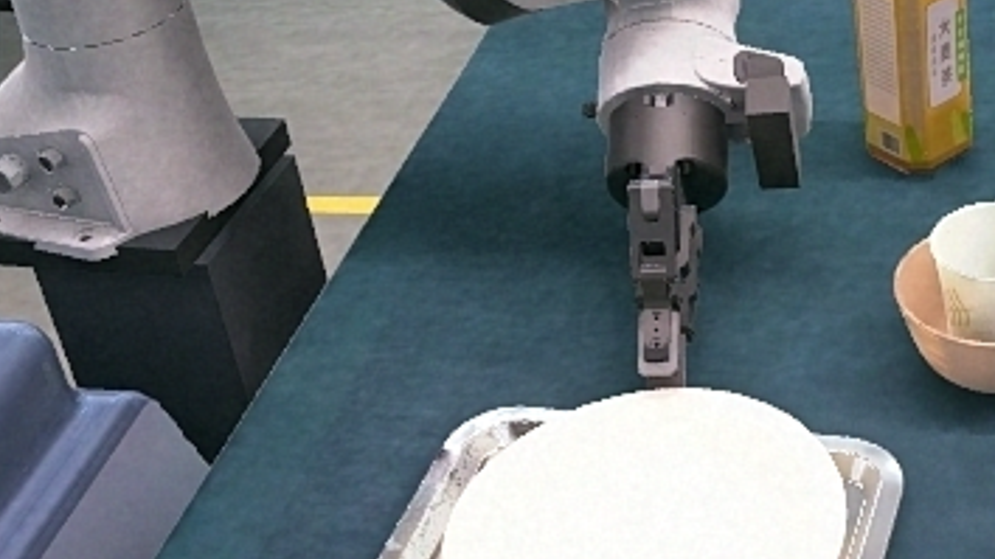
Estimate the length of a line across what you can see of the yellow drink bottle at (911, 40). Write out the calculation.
Physical size ≈ 7.1 cm
Edge pixels: (857, 43), (966, 37)
Apparent size = sqrt((966 - 857)^2 + (43 - 37)^2) = 109 px
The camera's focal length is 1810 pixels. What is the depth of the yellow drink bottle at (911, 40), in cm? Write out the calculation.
Distance = focal length * physical size / apparent size = 1810 * 7.1 / 109 = 117.9 cm
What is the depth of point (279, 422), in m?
1.07
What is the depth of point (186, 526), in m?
1.00
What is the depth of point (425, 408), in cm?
106.9
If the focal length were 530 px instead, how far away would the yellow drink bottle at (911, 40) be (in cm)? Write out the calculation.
Distance = focal length * physical size / apparent size = 530 * 7.1 / 109 = 34.5 cm
